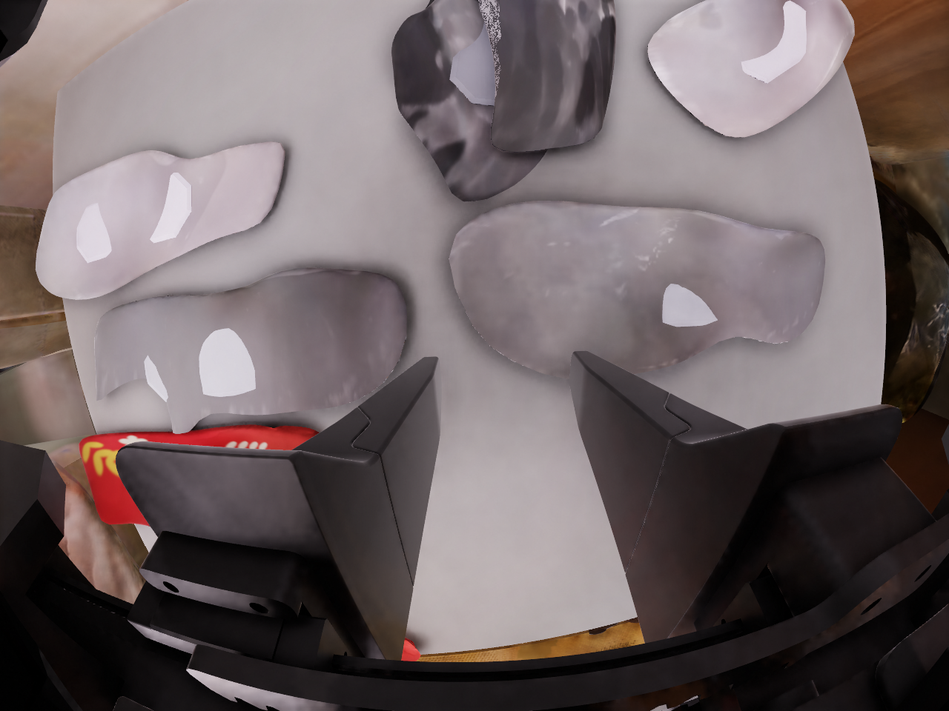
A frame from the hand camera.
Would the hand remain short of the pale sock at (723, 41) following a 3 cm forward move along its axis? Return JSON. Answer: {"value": true}
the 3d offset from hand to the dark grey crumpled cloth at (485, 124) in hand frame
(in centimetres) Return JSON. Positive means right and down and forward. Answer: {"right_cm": -0.4, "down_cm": -6.7, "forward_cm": 5.7}
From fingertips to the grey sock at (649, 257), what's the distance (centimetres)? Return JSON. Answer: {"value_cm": 7.1}
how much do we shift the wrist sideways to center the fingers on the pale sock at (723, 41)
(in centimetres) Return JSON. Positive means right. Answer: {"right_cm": 9.5}
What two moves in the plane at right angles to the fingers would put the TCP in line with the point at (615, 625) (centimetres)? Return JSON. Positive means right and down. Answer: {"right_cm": 12.7, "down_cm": 32.5}
